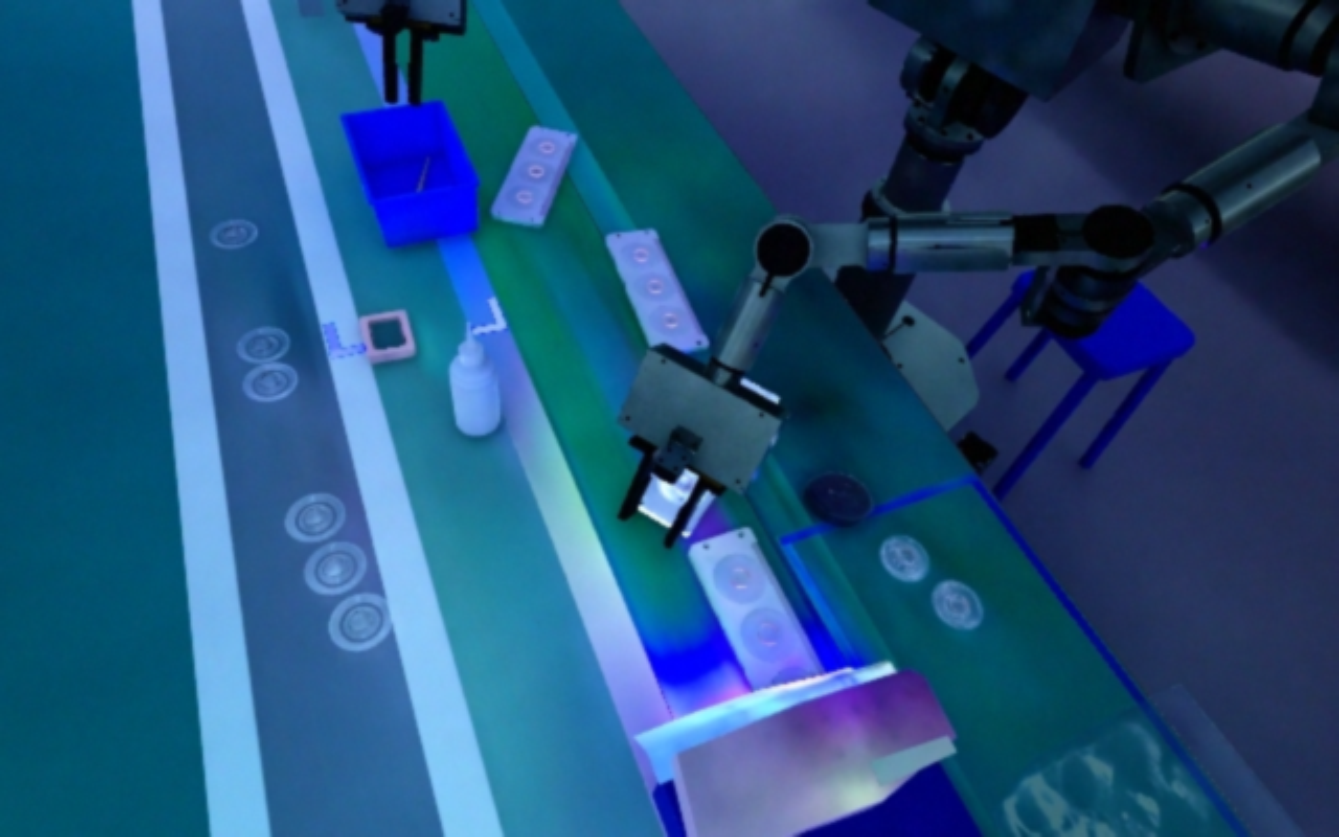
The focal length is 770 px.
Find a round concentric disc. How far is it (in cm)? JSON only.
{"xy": [344, 607], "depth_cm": 70.6}
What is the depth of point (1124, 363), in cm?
150.4
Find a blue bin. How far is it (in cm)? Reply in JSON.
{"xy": [390, 130], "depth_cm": 106.2}
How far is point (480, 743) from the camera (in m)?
0.654
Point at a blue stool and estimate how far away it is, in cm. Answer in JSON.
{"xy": [1132, 333], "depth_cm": 156.0}
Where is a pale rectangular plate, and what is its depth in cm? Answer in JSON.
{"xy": [524, 197], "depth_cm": 108.8}
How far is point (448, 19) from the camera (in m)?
0.905
